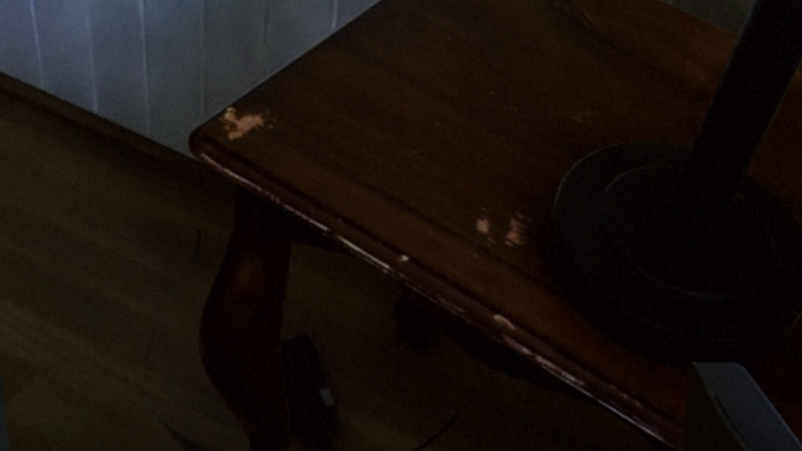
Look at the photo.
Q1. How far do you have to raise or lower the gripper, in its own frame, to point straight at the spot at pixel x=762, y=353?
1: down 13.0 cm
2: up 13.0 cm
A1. 1: down 13.0 cm

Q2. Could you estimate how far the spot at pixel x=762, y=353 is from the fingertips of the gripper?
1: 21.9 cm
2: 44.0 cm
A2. 2: 44.0 cm

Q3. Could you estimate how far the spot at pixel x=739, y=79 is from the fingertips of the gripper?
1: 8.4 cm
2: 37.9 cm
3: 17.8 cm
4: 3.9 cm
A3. 2: 37.9 cm

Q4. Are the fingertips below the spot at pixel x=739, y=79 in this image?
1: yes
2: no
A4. 1: yes

